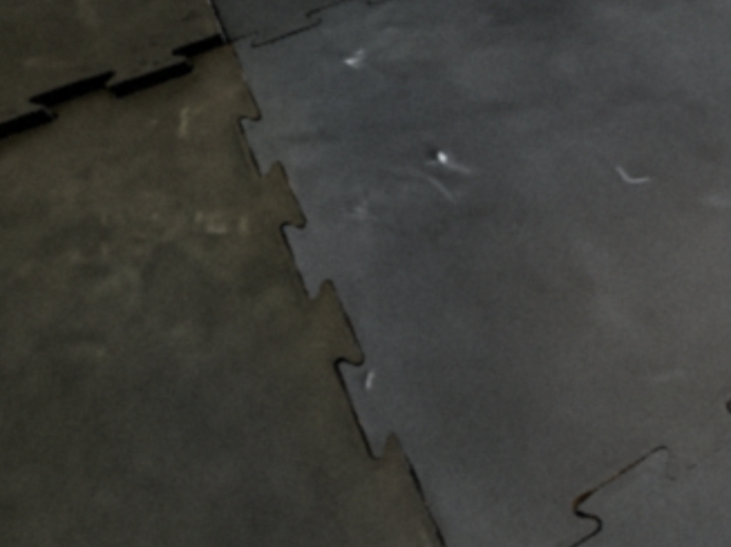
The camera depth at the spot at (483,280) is 0.413 metres.
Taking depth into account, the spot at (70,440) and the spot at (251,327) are 0.124 metres apart.
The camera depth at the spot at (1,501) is 0.428 metres.
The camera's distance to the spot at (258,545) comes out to 0.384 metres.
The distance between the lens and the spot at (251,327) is 0.437 metres.
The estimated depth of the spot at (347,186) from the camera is 0.466 metres.
